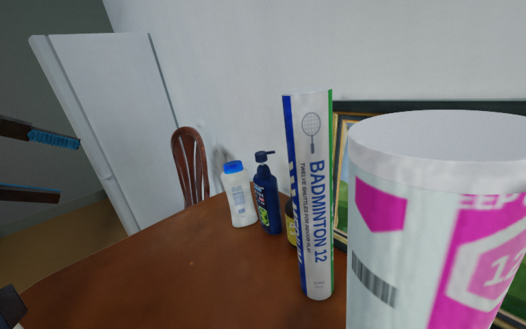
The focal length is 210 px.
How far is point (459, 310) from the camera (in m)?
0.085
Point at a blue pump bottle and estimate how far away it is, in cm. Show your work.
Location: (269, 224)
Edge pixels: (255, 194), (278, 191)
Span in the image = sqrt((278 - 255)^2 + (194 - 191)^2) = 23 px
True span ≈ 6.6 cm
Depth = focal length * true span / span in the image = 210 * 6.6 / 23 = 60.3 cm
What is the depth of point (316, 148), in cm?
29.4
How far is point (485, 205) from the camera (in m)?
0.065
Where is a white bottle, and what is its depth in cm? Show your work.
Location: (235, 169)
Edge pixels: (226, 196), (250, 191)
Span in the image = sqrt((250 - 226)^2 + (196 - 191)^2) = 25 px
True span ≈ 7.1 cm
Depth = focal length * true span / span in the image = 210 * 7.1 / 25 = 59.6 cm
